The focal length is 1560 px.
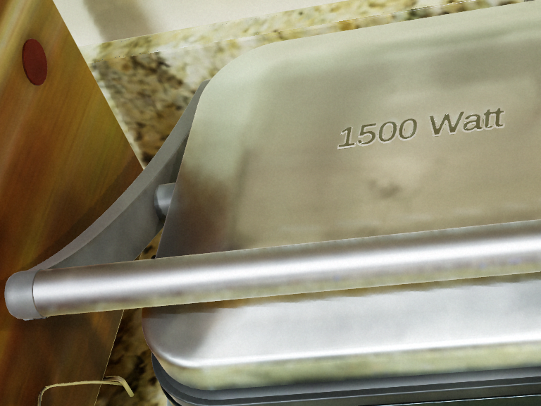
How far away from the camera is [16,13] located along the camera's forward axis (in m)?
0.837

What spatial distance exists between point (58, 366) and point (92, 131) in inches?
5.76

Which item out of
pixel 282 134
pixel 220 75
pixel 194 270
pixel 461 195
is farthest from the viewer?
pixel 220 75

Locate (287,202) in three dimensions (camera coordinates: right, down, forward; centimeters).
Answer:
(0.8, 0.0, 73.6)

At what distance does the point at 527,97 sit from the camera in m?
0.727

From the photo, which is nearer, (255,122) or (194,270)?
(194,270)

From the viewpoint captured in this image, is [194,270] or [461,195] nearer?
[194,270]

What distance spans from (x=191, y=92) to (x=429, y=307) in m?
0.329

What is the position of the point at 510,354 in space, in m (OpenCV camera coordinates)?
(0.103, 0.065, 0.672)

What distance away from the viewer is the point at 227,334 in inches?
28.19

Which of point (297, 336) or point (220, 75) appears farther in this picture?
point (220, 75)

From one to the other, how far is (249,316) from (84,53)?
12.50 inches

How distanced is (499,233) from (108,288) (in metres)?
0.169

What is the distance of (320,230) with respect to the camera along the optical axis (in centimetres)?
71.8

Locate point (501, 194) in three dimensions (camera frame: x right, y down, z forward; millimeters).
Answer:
(103, -4, 694)

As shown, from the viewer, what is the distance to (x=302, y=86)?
0.788 meters

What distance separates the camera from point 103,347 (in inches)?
35.01

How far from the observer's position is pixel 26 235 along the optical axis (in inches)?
32.32

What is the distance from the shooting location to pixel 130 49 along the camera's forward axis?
3.156ft

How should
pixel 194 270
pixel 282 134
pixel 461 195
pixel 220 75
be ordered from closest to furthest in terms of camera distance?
pixel 194 270 → pixel 461 195 → pixel 282 134 → pixel 220 75

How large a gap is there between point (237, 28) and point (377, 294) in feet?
0.961

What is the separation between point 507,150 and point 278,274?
0.138m

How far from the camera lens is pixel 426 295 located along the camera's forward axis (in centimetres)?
68.7
